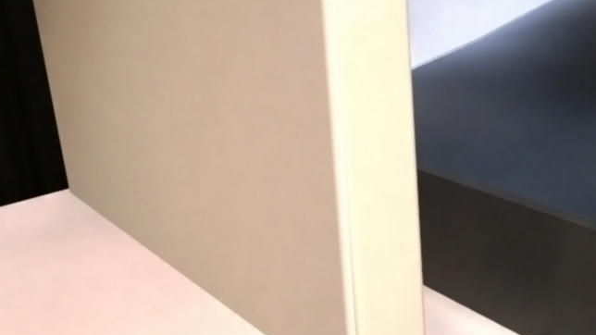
The surface at x=476, y=84 and the surface at x=375, y=169 are 45 millimetres apart.
As far as I can tell, the surface at x=279, y=231 is 121 millimetres from the camera.
Along the camera's viewing axis, the surface at x=476, y=84 is 146 millimetres out.
The surface at x=488, y=313 lies at roughly 130 millimetres from the camera.
Of the surface at x=85, y=4 and the surface at x=375, y=169, the one farther from the camera is the surface at x=85, y=4.
The surface at x=192, y=22 lies at roughly 127 millimetres from the camera.
In this image, the depth of the surface at x=177, y=282 is roughly 151 millimetres.
